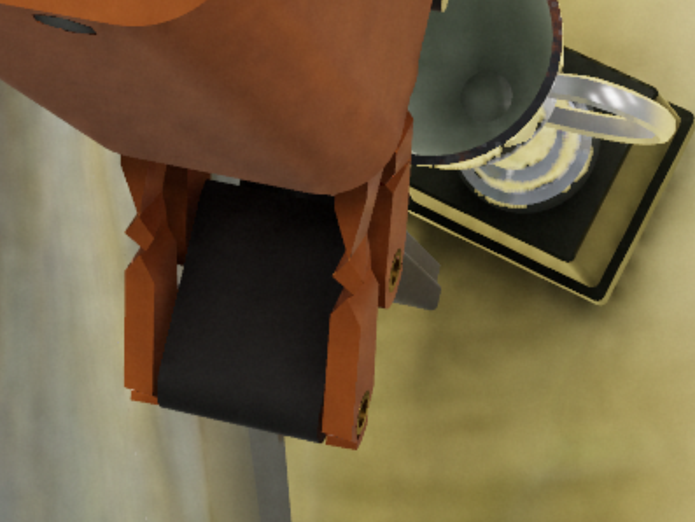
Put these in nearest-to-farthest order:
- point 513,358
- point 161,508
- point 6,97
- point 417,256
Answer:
point 6,97
point 417,256
point 161,508
point 513,358

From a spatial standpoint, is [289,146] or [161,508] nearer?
[289,146]

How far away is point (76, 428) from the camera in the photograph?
35.5 cm

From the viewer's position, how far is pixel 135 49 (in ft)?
0.578

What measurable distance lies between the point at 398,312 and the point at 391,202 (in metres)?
0.227

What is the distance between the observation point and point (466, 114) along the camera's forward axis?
411 mm

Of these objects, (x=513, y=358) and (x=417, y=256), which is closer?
(x=417, y=256)

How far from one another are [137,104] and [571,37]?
11.87 inches

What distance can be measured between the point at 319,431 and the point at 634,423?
0.214m

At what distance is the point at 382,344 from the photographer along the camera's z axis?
1.626ft

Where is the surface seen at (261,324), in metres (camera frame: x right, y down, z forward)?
(-0.011, 0.008, 0.278)

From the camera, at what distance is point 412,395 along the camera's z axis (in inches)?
19.39

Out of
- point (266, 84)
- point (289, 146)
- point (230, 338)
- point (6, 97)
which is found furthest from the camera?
point (6, 97)

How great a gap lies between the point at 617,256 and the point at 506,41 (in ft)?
0.289

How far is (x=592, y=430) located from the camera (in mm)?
483

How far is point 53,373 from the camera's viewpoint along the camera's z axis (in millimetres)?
337

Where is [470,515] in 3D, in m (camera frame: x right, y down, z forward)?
(0.028, 0.057, 0.486)

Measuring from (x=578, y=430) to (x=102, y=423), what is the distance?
137 millimetres

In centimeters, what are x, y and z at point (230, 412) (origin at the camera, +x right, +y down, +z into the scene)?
(-1.5, 2.0, 27.9)

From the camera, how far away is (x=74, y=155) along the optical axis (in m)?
0.372

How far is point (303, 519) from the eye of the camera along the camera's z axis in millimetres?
494

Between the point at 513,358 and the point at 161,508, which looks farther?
the point at 513,358

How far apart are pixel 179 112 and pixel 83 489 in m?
0.163
